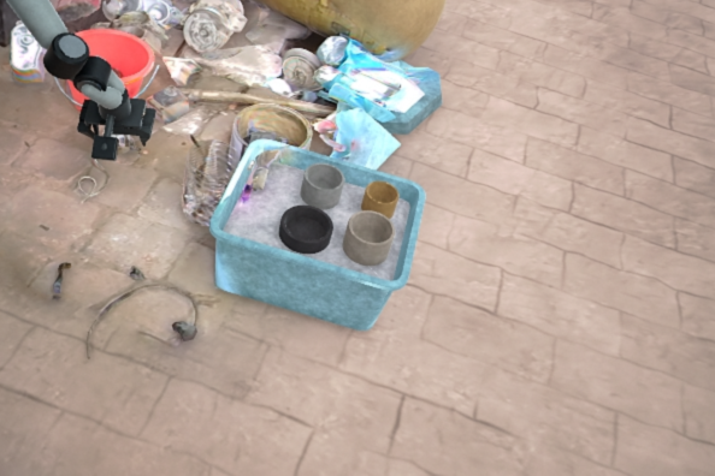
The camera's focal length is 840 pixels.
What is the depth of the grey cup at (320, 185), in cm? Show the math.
Actual size ≈ 7.0 cm
Opposite edges: (302, 180), (341, 191)
Size in the image = √((341 − 302)² + (191 − 180)²) = 41 px
Depth = focal length × actual size ÷ size in the image = 840 × 7.0 ÷ 41 = 143.4 cm
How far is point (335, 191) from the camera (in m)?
1.44
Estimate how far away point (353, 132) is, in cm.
173.4
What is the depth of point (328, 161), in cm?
152.4
